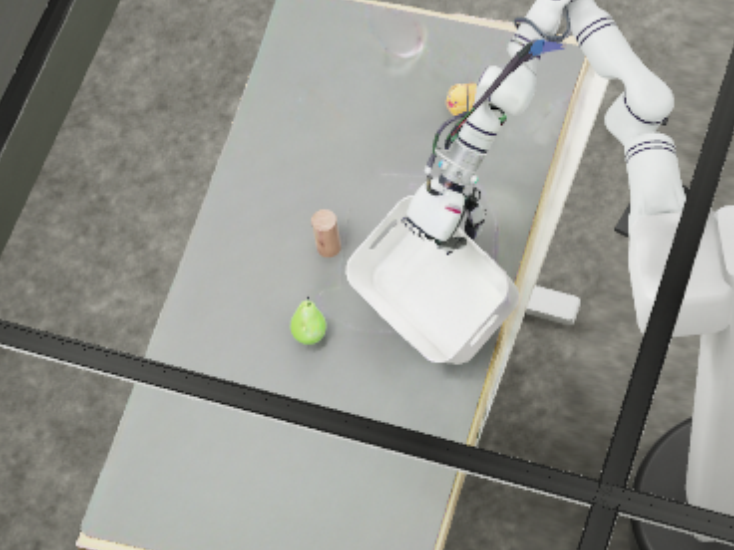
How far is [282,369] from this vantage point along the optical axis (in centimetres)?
404.2

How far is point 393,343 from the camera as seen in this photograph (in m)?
4.05

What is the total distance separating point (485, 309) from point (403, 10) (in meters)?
0.72

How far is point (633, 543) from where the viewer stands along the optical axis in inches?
176.55

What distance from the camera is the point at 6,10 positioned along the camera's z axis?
15.796ft

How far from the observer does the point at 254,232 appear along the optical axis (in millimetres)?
4189

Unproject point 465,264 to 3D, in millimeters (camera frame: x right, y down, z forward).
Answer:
(177, -20, 4035)

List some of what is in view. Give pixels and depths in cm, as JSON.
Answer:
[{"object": "wooden cylinder", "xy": [328, 244], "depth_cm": 410.5}, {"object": "green pear", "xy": [302, 327], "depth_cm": 401.6}]

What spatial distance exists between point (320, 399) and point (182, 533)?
0.34 metres

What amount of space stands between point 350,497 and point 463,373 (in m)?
0.31

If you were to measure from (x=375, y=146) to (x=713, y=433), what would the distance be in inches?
33.02

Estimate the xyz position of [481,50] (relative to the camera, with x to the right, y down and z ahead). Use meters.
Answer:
(0.221, -0.433, 4.349)

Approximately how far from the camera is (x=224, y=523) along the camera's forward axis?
3.90 metres

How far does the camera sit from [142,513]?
392.5cm

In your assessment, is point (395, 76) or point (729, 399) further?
point (395, 76)

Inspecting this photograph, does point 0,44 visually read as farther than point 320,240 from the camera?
Yes

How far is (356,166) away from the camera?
424.2cm

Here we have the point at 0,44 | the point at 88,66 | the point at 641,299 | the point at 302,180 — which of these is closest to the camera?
the point at 641,299
